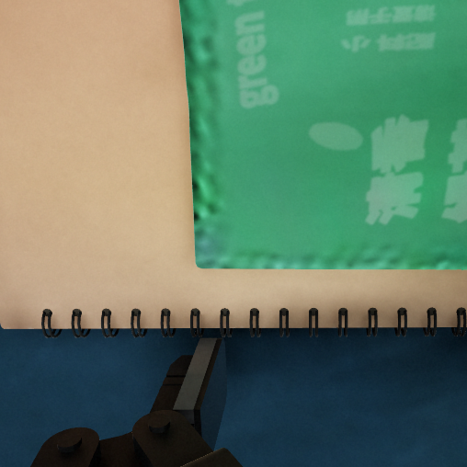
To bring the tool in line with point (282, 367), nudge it left.
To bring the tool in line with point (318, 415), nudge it left.
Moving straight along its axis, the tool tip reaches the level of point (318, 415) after 0.9 cm.
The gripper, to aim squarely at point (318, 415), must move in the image down.
